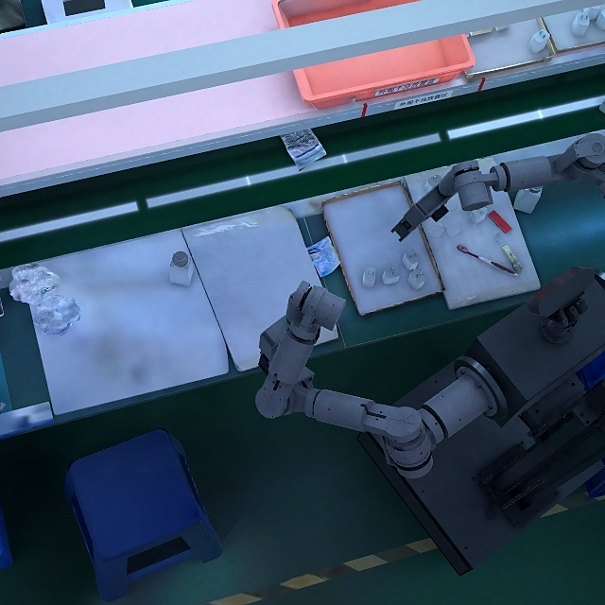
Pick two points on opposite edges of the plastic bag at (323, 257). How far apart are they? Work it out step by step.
Actual span ≈ 7.1 cm
Opposite edges: (313, 262), (336, 251)
Span in pixels = √((336 - 313)² + (262 - 251)²) = 25 px
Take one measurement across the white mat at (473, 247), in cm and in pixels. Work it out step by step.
Actual span ≈ 26.5 cm
Opposite edges: (435, 260), (521, 233)
Span in pixels = √((521 - 435)² + (260 - 233)²) = 90 px
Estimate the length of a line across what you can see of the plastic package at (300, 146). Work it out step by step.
Actual span ≈ 9.5 cm
Opposite edges: (289, 153), (316, 137)
Span in pixels = √((316 - 289)² + (153 - 137)²) = 31 px
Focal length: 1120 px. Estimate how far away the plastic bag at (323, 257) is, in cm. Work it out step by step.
Distance from the camera = focal length · actual span / span in pixels = 1120 · 7.1 / 25 = 318.1 cm
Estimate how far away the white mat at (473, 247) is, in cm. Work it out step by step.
Distance from the camera = focal length · actual span / span in pixels = 1120 · 26.5 / 90 = 329.8 cm
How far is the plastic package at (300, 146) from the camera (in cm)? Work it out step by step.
Distance from the camera = focal length · actual span / span in pixels = 1120 · 9.5 / 31 = 343.2 cm
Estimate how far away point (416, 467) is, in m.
2.486
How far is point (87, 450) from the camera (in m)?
3.617
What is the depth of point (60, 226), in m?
3.098
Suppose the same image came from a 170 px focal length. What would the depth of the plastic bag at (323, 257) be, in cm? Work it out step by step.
Distance from the camera = focal length · actual span / span in pixels = 170 · 7.1 / 25 = 48.3 cm
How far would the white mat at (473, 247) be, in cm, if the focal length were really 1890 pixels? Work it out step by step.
Distance from the camera = focal length · actual span / span in pixels = 1890 · 26.5 / 90 = 556.5 cm
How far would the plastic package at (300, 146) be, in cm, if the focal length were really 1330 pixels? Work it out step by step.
Distance from the camera = focal length · actual span / span in pixels = 1330 · 9.5 / 31 = 407.6 cm
